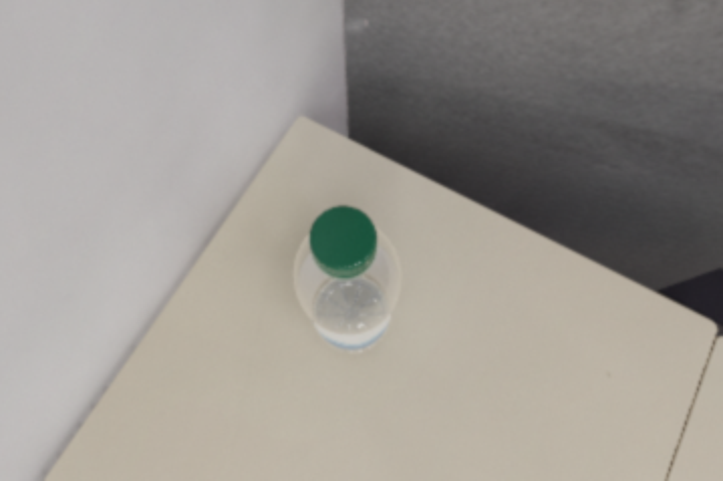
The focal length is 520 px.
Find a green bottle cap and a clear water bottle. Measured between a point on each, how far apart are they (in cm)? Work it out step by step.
Green bottle cap: at (351, 254), depth ≈ 22.6 cm
Clear water bottle: at (373, 300), depth ≈ 26.2 cm
Difference in the image plane ≈ 3.1 cm
Depth difference = 26.2 − 22.6 = 3.6 cm
Straight-line distance = √(difference in the image plane² + depth difference²) = √(3.1² + 3.6²) = 4.8 cm
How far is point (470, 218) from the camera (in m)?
0.461
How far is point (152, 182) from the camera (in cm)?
34.8
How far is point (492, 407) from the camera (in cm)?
40.3
